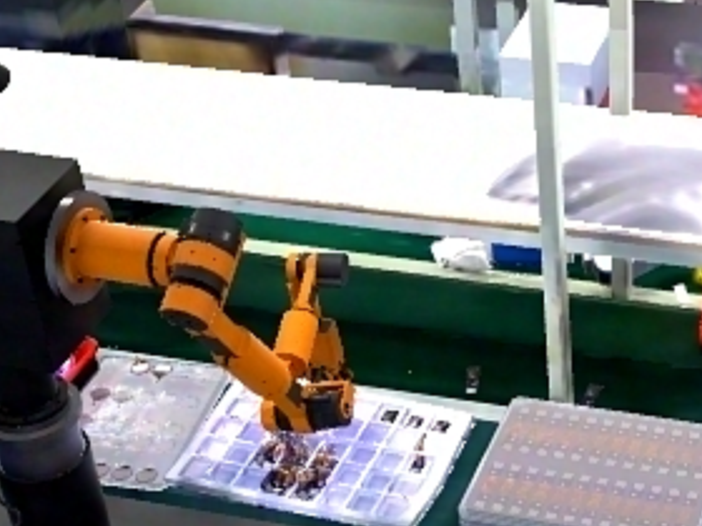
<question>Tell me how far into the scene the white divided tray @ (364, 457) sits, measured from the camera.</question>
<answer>The white divided tray @ (364, 457) sits about 3.24 metres away.</answer>
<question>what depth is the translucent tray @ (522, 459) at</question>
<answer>I'd estimate 3.07 metres.</answer>
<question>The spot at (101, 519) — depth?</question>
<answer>Its depth is about 3.03 metres.</answer>
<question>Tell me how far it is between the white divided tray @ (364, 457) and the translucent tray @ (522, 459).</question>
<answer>Best guess: 0.32 metres.</answer>
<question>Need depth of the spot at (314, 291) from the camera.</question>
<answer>Close to 3.05 metres.</answer>
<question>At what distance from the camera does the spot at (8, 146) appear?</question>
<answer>It's roughly 3.46 metres from the lens.</answer>
